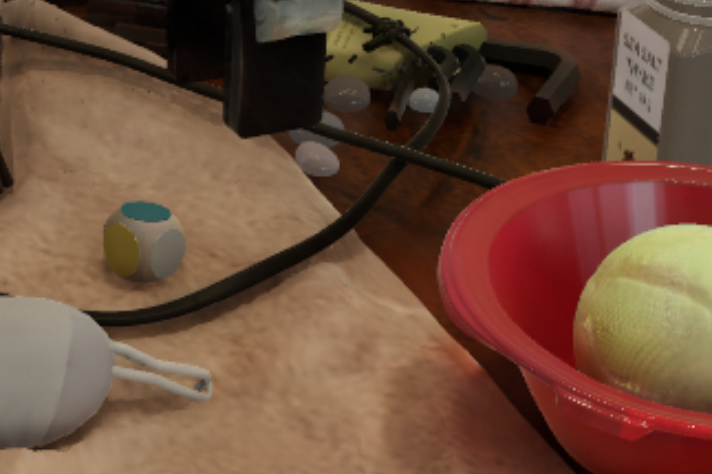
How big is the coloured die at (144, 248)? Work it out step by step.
Real size ≈ 2.5 cm
Endpoints: (144, 201), (144, 281)
Size in pixels = 281 − 201 = 80 px
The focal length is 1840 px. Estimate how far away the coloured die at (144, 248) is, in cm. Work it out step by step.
Depth = focal length × real size ÷ size in pixels = 1840 × 2.5 ÷ 80 = 57.5 cm
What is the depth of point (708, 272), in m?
0.483
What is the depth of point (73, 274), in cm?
56.5
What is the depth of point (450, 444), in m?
0.500
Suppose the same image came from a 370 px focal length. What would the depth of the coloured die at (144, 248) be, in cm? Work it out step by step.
Depth = focal length × real size ÷ size in pixels = 370 × 2.5 ÷ 80 = 11.6 cm
